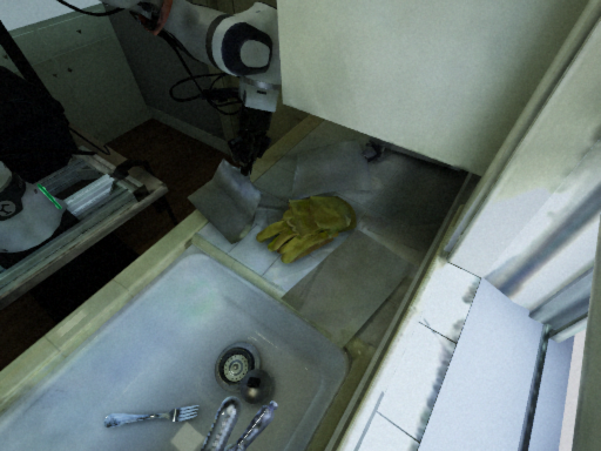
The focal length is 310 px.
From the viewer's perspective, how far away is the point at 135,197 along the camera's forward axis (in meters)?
0.832

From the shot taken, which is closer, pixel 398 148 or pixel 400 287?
pixel 400 287

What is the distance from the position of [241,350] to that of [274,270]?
23.9 centimetres

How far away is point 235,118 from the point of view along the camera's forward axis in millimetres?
2137

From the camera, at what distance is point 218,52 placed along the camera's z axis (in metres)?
0.541

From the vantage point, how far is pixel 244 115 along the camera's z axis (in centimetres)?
68.2

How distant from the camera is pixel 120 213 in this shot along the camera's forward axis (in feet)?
2.679

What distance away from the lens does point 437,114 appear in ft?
1.259

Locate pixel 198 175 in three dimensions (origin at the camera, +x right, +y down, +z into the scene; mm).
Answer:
(-756, -371, 2289)

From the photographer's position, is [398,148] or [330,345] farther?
[398,148]

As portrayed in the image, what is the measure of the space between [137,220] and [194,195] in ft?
4.651

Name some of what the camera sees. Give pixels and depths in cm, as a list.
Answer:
- yellow gloves [328, 214]: 75.8 cm
- metal cap [250, 389]: 70.5 cm
- grey cloth [225, 214]: 80.2 cm
- sink drain strainer [241, 364]: 77.2 cm
- light grey sheet [322, 163]: 91.3 cm
- clip [376, 148]: 94.3 cm

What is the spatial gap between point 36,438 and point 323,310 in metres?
0.618

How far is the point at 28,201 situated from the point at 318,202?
25.35 inches

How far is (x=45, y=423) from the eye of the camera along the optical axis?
609mm

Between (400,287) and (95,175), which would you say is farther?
(95,175)

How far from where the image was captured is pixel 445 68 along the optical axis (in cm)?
34.5

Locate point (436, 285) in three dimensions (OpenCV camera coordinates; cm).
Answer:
(17.1, 7.6, 38.7)
